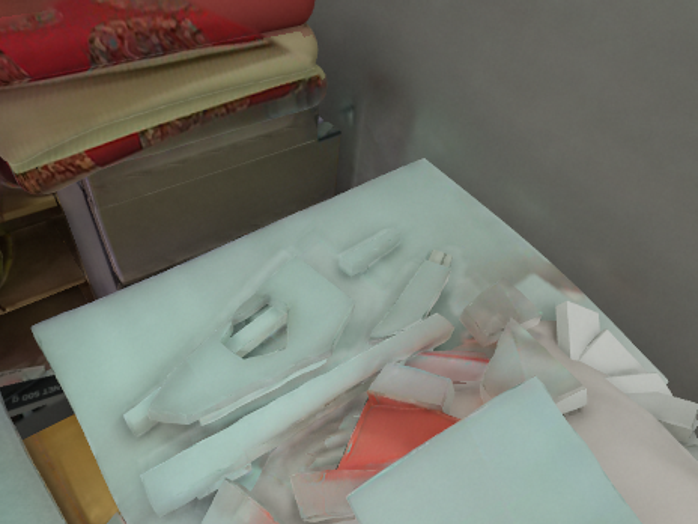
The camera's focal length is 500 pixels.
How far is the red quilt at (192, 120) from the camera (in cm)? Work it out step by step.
Actual size ≈ 38.1 cm
Edge pixels: (16, 179), (326, 77)
Apparent size = √((326 − 16)² + (179 − 77)²) = 326 px
Depth = focal length × actual size / apparent size = 500 × 38.1 / 326 = 58.4 cm
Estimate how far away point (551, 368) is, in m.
0.37
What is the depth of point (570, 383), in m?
0.35
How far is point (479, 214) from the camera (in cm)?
60.4
